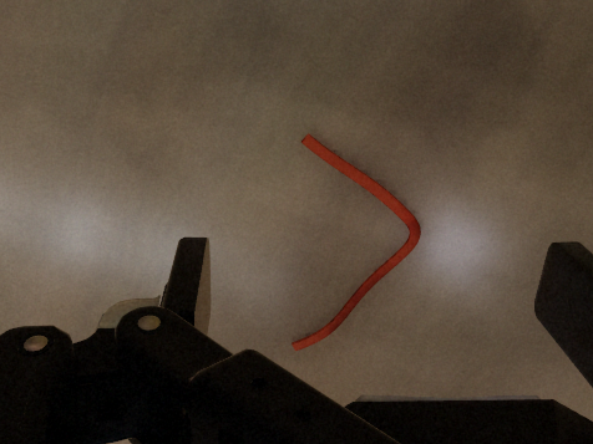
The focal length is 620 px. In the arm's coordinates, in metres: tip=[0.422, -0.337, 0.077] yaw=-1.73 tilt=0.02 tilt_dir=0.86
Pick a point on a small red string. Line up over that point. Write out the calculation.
Small red string: pixel (320, 333)
Where the gripper would land: (353, 210)
Error right in the picture ≈ -0.007 m
Error up in the picture ≈ -0.044 m
Picture right, in the arm's axes = (cos(yaw), sin(yaw)) = (cos(-1.73), sin(-1.73)) = (-0.159, -0.987)
Picture up, in the arm's axes = (-sin(yaw), cos(yaw)) = (0.987, -0.159)
Move = error right · picture right + error up · picture up = -0.007 · (-0.159, -0.987) + (-0.044) · (0.987, -0.159) = (-0.042, 0.014) m
Target = tip + move = (0.422, -0.337) + (-0.042, 0.014) = (0.380, -0.323) m
Length of the move = √((-0.042)² + 0.014²) = 0.044 m
Lined up before the move (within 0.02 m)? 0.044 ≥ 0.02, so no
